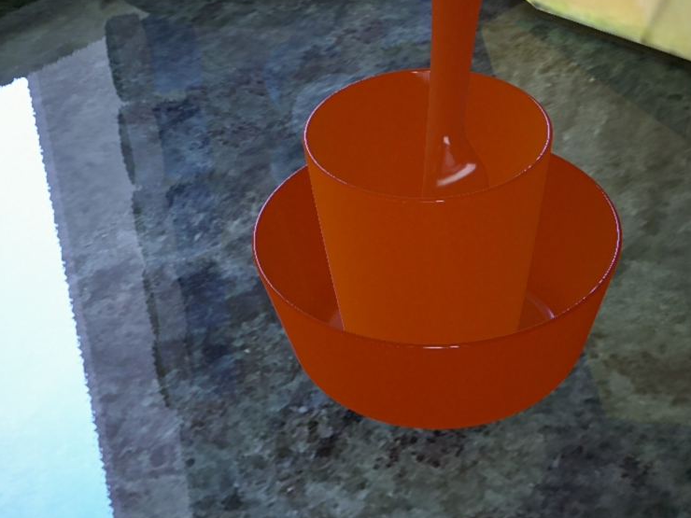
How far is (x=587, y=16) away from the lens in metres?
0.699

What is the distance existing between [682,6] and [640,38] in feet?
0.097

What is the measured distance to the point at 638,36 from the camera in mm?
685

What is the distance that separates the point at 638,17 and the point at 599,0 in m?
0.020

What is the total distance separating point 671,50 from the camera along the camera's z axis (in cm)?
67.6

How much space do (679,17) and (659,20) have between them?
0.034ft

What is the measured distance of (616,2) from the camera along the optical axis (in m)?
0.683

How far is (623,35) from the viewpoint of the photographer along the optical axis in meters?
0.690

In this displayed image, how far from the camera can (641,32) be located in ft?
2.240

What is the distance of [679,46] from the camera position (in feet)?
2.206

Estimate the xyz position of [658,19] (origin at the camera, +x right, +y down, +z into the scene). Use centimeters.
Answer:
(13.6, -10.4, 67.3)

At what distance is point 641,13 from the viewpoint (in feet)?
2.223

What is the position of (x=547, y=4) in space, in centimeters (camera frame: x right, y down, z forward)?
(9.3, -11.7, 71.1)

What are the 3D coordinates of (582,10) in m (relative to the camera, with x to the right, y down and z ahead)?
(0.107, -0.112, 0.699)

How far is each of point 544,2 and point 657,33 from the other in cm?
6.0

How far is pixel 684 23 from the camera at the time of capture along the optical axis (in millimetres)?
664
